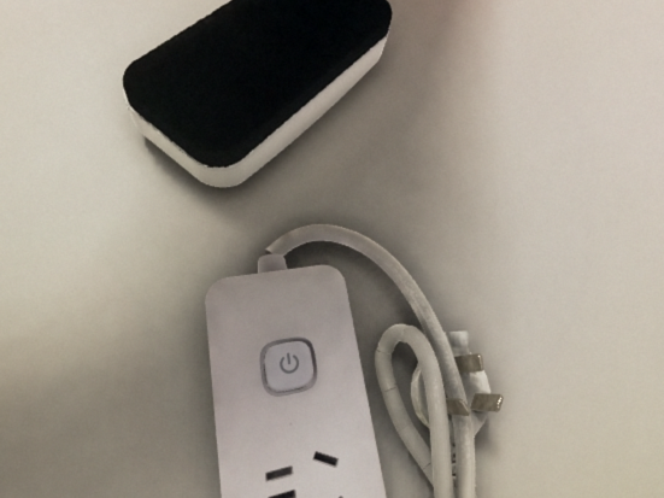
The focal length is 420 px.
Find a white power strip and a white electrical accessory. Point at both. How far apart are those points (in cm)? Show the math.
White power strip: pixel (306, 339), depth ≈ 14.1 cm
White electrical accessory: pixel (435, 391), depth ≈ 14.9 cm
Gap in the image plane ≈ 4.9 cm
Depth gap = 14.9 − 14.1 = 0.8 cm
Total distance = √(gap in the image plane² + depth gap²) = √(4.9² + 0.8²) = 5.0 cm
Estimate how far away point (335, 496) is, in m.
0.127
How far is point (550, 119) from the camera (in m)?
0.252
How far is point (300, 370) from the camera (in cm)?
13.6
